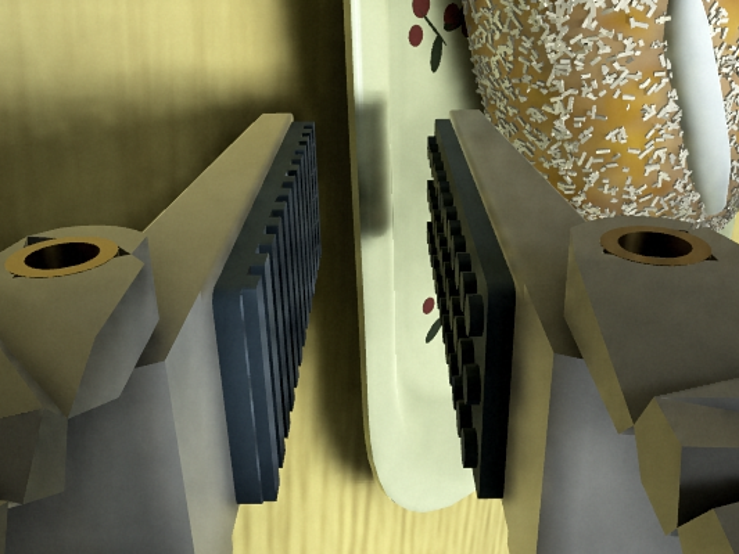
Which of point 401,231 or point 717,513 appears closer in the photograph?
point 717,513

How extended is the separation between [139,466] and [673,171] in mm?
110

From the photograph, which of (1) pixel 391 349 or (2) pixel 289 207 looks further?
(1) pixel 391 349

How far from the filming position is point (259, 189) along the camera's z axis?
0.074m

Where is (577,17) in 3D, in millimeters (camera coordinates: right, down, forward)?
(31, -38, 111)

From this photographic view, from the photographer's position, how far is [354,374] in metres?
0.143

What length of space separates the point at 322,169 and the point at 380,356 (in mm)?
32

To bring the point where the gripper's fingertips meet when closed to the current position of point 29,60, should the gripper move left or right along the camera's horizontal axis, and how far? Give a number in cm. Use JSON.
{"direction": "left", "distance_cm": 3.9}

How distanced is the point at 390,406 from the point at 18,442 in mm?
104

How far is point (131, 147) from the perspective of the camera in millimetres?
99

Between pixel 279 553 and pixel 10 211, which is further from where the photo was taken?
pixel 279 553

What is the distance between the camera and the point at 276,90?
0.113 meters

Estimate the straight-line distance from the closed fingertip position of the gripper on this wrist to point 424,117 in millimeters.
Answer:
35

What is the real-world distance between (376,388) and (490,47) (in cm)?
6.0

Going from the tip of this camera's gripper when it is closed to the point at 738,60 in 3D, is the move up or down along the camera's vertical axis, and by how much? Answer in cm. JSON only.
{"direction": "up", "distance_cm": 2.2}

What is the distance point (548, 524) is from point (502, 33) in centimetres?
9.5

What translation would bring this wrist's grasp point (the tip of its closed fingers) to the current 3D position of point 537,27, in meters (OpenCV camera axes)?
(0.025, -0.027, 0.012)

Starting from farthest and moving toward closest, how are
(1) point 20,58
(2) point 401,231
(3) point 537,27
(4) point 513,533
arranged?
(2) point 401,231
(3) point 537,27
(1) point 20,58
(4) point 513,533

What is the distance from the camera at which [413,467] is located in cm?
14.0

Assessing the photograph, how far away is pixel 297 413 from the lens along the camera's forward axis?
0.135 meters

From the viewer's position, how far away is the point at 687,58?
0.111m

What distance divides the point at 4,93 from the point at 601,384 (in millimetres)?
77

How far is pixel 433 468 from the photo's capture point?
0.146m

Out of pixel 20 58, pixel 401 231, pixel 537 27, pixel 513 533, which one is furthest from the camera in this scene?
pixel 401 231

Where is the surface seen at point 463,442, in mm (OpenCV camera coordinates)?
(7, 13, 60)

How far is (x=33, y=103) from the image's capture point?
0.292 ft

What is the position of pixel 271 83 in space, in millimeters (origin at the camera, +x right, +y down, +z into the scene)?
(-14, -28, 112)
